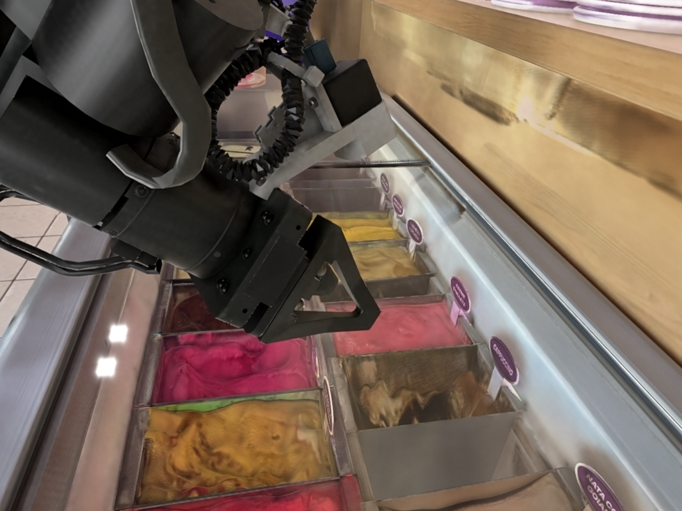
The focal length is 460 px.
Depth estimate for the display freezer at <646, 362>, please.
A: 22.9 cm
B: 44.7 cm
B: 44.7 cm
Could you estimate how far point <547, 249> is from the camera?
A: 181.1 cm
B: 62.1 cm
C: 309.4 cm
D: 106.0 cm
B: 62.1 cm
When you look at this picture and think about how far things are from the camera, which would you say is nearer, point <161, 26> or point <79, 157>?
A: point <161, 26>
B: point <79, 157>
A: point <161, 26>
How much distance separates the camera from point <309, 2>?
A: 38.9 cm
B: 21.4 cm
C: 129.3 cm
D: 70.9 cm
B: 21.4 cm
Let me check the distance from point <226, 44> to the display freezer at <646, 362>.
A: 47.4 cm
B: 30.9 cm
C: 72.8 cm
A: 47.4 cm
